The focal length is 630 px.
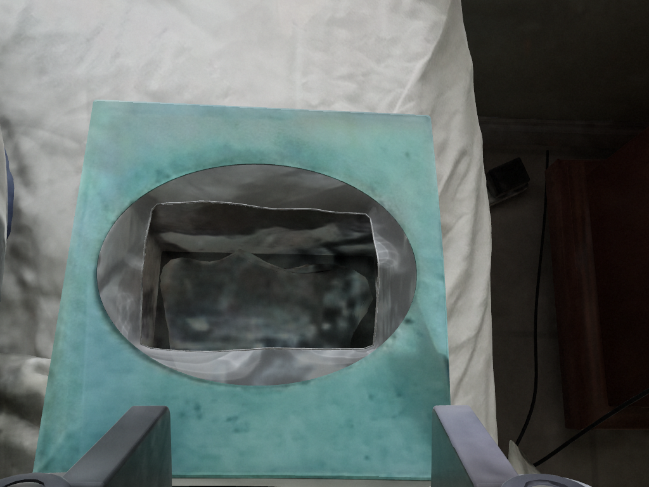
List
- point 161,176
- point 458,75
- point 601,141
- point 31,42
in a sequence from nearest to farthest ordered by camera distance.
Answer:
point 161,176
point 31,42
point 458,75
point 601,141

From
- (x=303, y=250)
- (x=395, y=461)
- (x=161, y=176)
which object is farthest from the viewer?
(x=303, y=250)

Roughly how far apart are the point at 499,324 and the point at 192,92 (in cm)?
76.7

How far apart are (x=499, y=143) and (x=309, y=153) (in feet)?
3.04

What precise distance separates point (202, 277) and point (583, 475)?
85.5 cm

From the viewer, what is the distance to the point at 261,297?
0.949 feet

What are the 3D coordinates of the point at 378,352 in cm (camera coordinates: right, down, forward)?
(1.5, 3.0, 17.6)

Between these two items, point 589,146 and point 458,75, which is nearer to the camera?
point 458,75

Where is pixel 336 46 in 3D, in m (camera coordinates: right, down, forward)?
(0.007, -0.109, 0.349)

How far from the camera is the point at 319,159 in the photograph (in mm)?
197

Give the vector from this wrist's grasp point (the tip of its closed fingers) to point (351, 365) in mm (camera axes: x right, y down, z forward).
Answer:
(12, -8, 49)

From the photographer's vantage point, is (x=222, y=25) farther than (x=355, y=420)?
Yes

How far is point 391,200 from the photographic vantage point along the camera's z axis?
194 mm

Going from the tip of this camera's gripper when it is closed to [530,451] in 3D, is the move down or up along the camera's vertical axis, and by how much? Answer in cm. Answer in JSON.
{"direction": "down", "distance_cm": 27.2}

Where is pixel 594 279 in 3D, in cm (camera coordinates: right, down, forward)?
(38.0, 5.1, 88.4)

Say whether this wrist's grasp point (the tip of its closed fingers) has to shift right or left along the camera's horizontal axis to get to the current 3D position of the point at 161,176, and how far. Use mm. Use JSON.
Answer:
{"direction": "left", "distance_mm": 45}

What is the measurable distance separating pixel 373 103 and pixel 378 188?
0.530 ft

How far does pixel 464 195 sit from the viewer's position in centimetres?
37.9

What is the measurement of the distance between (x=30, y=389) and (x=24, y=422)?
0.64 inches

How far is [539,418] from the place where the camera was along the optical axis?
37.78 inches

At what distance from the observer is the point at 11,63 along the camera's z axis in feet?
1.14

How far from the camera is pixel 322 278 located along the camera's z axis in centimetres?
29.2

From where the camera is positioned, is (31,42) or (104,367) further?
(31,42)

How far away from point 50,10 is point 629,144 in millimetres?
698

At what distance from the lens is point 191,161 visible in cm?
19.4

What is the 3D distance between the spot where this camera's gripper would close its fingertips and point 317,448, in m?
0.04

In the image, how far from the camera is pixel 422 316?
0.18m
